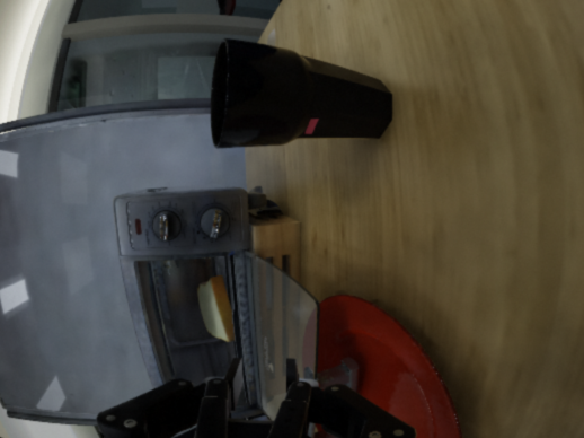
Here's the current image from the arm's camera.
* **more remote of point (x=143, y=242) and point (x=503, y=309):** point (x=143, y=242)
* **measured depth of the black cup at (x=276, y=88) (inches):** 5.9
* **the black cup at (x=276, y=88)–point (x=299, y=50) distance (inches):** 9.5
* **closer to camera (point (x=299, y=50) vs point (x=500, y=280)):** point (x=500, y=280)
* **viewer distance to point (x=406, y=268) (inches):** 7.9
